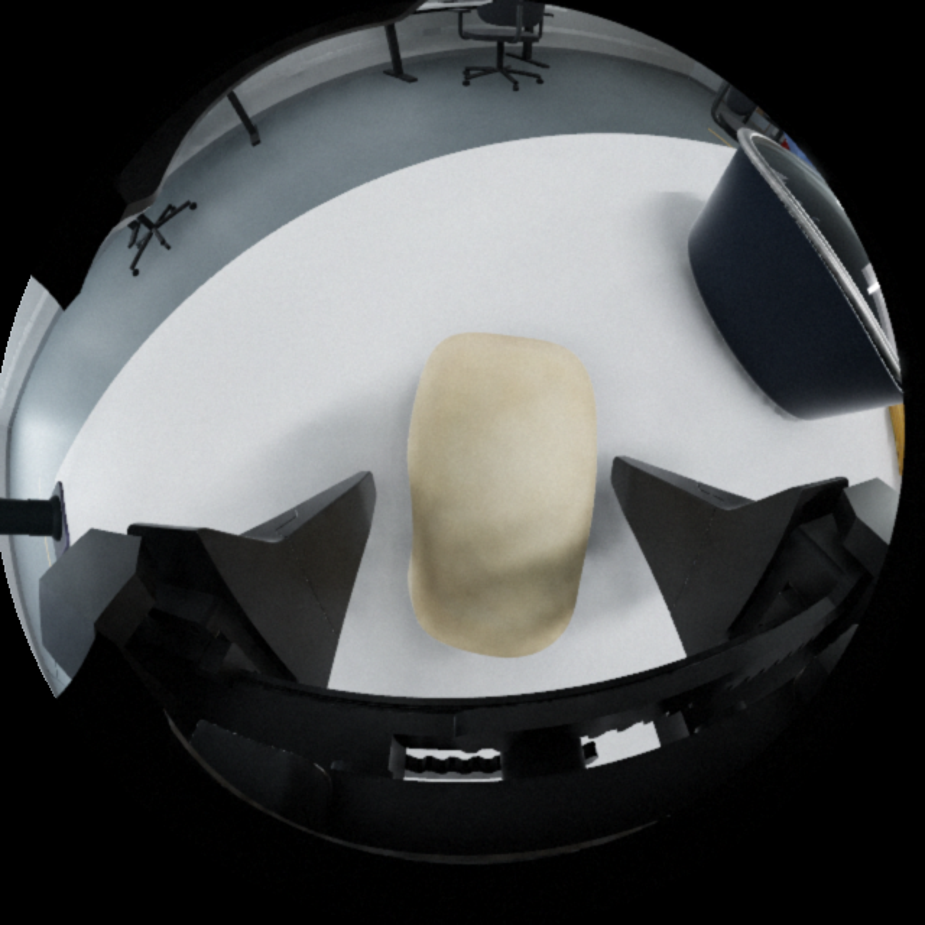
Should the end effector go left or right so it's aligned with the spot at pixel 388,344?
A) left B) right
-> A
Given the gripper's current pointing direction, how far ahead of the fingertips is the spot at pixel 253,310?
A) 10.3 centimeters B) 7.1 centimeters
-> B
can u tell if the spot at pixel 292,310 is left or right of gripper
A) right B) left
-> B
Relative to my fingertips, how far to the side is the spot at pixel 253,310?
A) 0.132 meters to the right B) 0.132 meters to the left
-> B
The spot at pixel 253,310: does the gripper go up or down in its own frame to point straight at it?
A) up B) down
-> A
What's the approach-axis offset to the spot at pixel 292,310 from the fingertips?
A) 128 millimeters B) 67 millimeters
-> B
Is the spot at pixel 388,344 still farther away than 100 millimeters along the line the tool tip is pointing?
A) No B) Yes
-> A
